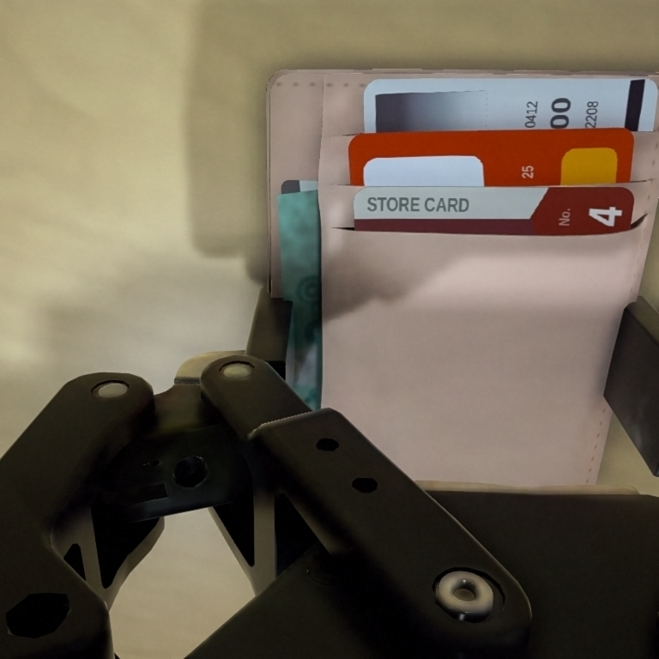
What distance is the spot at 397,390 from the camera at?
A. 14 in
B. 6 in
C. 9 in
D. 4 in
B
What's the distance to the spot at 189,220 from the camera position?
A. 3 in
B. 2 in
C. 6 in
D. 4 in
C
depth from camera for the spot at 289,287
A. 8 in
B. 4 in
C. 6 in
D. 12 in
C
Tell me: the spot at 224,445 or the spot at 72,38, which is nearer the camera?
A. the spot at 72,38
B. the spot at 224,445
B
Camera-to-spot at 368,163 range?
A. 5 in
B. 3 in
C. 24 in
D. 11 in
A
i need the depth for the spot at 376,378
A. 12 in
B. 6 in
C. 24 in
B
